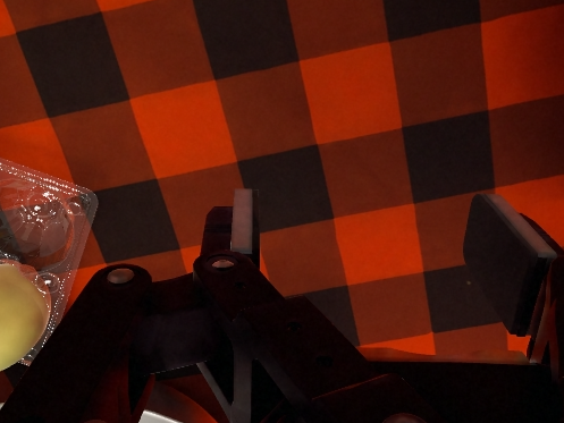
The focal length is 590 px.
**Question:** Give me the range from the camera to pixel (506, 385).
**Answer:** Approximately 9 cm.

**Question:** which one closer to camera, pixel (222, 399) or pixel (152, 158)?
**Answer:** Should be pixel (222, 399).

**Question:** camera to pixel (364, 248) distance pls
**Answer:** 30 cm, roughly.

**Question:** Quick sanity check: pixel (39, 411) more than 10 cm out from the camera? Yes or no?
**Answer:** no

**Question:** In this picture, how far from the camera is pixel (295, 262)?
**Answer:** 31 cm or so.

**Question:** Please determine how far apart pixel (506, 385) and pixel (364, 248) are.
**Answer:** 21 cm

